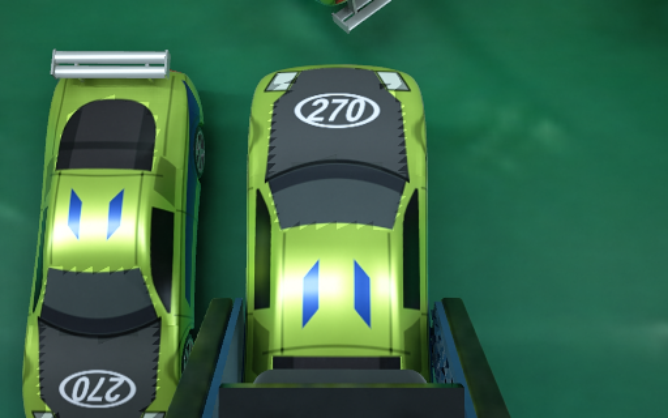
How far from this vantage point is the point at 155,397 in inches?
8.60

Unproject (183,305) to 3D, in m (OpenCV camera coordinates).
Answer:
(-0.053, 0.034, 0.227)

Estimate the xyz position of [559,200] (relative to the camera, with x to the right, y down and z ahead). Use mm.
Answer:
(90, -3, 258)

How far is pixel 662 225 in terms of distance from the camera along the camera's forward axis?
0.256 metres

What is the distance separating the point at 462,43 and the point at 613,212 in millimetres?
92

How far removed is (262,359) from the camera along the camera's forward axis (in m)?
0.172

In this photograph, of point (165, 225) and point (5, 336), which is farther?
point (5, 336)

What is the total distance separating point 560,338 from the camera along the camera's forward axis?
0.806 feet

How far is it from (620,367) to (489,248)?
0.212 ft

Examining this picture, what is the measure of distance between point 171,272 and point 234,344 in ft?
0.209

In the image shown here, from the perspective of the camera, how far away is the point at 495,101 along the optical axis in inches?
10.54

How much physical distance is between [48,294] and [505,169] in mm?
176

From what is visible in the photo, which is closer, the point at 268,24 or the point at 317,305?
the point at 317,305

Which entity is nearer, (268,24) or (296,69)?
(296,69)

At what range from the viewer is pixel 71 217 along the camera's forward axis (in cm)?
21.4

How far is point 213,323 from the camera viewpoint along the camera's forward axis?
6.82 inches

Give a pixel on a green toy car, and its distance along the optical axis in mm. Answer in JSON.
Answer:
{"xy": [316, 231], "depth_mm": 173}

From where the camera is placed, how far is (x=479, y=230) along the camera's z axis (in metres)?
0.255
